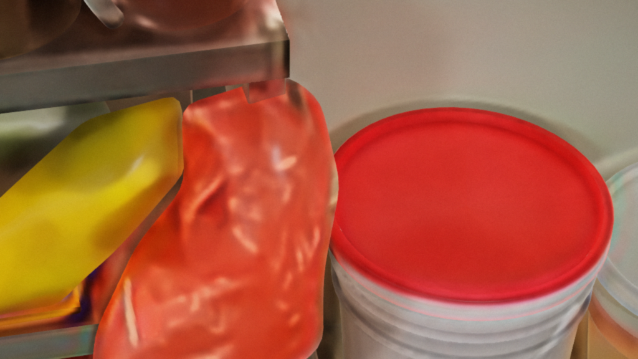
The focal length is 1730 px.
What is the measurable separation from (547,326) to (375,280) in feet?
0.61

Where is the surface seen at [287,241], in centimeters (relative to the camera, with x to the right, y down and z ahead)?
(-2.5, 4.8, 134.9)

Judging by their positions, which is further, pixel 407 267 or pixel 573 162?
pixel 573 162

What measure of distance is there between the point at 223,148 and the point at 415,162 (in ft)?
1.71

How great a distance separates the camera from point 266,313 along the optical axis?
1.36m

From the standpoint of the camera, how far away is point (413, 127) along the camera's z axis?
6.168ft

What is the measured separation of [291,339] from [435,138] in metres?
0.55

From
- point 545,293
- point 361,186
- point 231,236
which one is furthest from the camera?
point 361,186

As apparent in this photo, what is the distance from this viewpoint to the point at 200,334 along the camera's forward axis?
1.39 metres

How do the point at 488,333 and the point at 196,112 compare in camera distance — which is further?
the point at 488,333

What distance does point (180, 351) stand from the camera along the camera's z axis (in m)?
1.40

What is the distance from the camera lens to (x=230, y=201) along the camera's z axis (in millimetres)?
1352

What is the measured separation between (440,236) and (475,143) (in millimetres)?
158

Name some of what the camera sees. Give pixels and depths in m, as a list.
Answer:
- red plastic bag (253, 204): 1.346 m

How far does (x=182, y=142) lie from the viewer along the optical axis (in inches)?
54.60

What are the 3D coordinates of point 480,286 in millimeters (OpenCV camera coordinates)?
(159, 106, 1705)

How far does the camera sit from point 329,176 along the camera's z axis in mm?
1366

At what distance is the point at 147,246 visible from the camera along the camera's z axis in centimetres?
140.8
